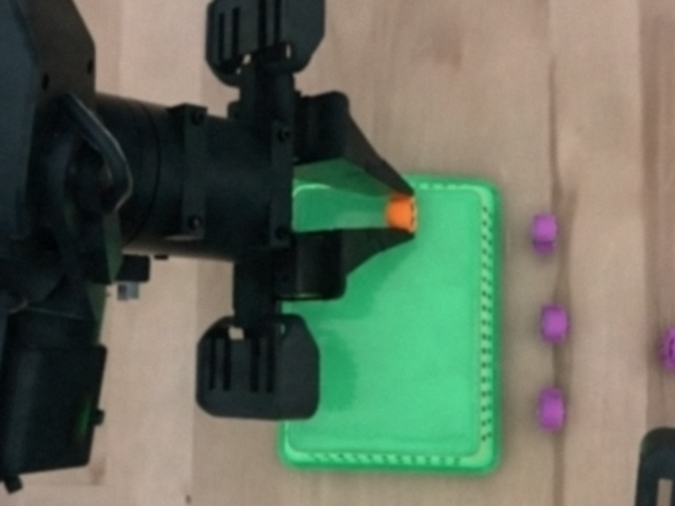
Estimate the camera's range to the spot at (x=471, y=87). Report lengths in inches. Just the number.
23.8
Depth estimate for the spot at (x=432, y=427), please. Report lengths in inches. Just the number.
20.8
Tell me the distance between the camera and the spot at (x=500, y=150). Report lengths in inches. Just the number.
23.6
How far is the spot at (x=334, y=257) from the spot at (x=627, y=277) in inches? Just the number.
8.0
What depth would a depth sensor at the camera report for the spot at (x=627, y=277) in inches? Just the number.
23.1
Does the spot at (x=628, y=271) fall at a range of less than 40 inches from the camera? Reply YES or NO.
YES
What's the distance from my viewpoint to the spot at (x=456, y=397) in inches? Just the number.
20.8
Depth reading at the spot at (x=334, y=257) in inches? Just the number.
17.7
